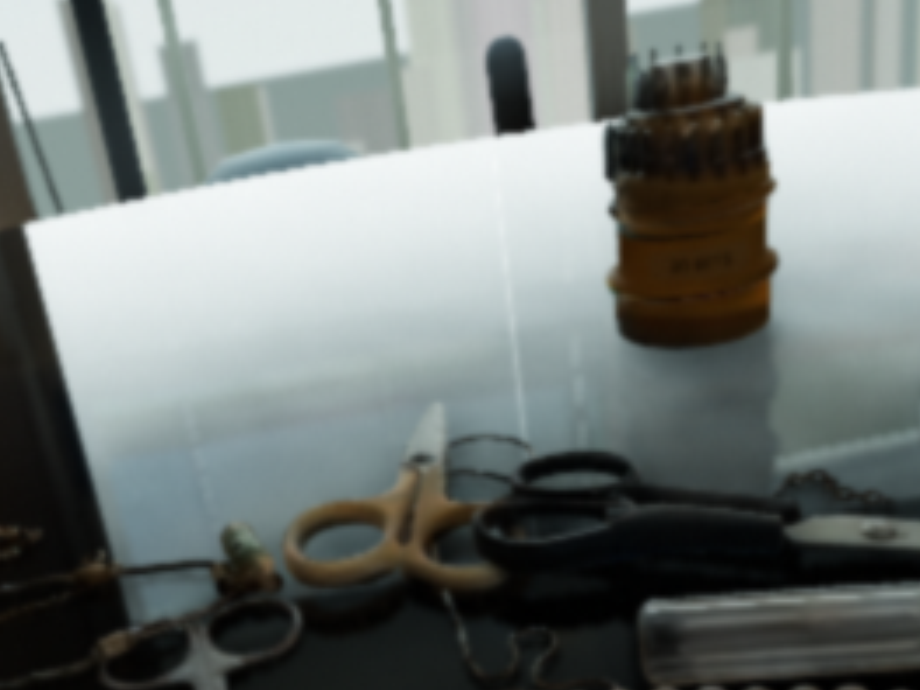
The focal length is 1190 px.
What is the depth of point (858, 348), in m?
0.35
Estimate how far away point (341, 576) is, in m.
0.26
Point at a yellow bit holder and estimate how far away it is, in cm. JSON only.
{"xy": [694, 187], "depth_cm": 35.2}
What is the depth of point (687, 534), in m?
0.25
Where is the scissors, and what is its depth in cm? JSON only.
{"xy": [648, 527], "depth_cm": 24.8}
